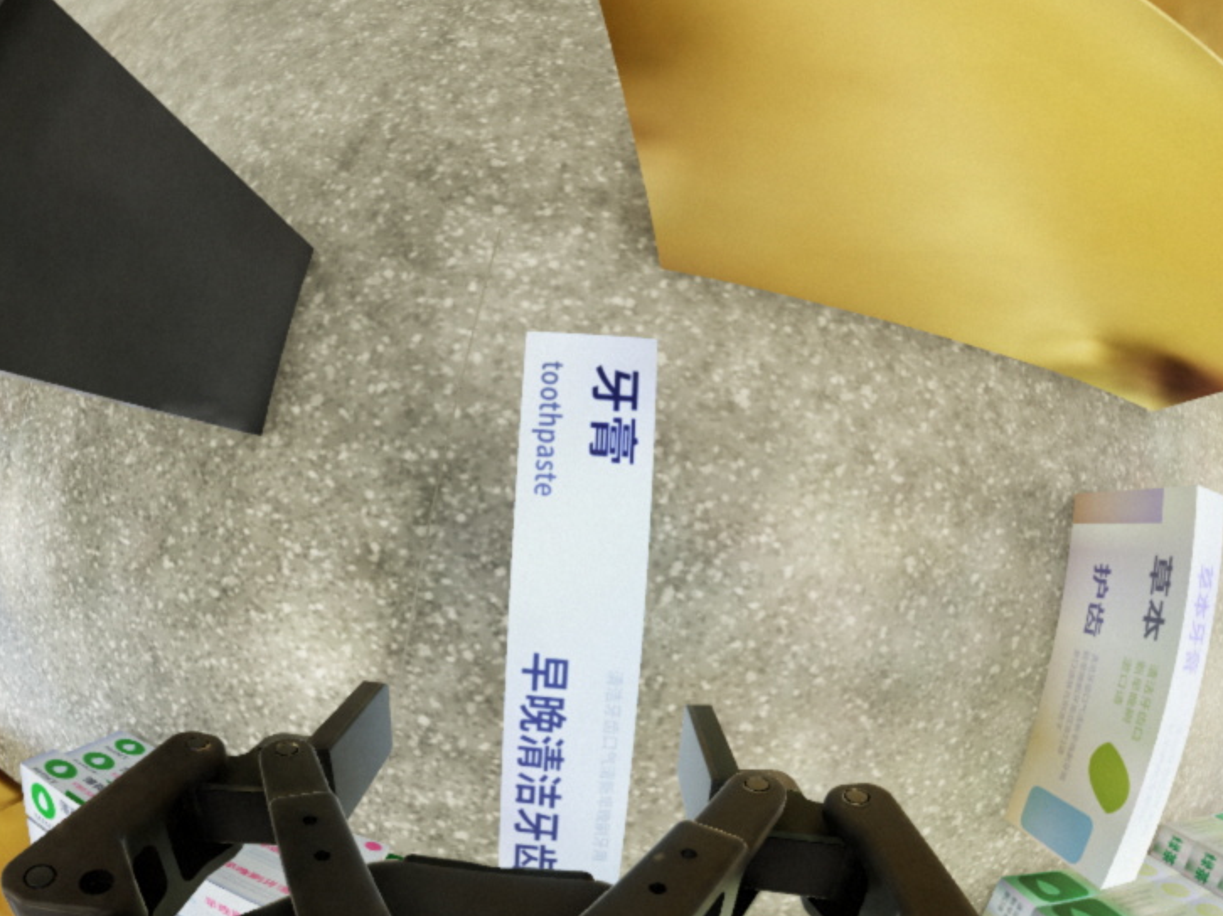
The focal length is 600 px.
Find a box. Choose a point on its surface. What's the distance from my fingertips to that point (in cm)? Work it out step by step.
Where the fingertips would meet: at (537, 715), depth ~ 15.5 cm
Box: at (560, 713), depth ~ 21.2 cm
Ahead = object depth - fingertip depth = 21.2 - 15.5 = 5.7 cm
Right of the fingertips ~ 0.6 cm
Down from the fingertips ~ 2.2 cm
Total distance = sqrt(ahead**2 + right**2 + down**2) = sqrt(5.7**2 + 0.6**2 + 2.2**2) = 6.1 cm
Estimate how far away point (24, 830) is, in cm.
30.5
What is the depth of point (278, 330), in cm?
34.3
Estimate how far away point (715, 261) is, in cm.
32.6
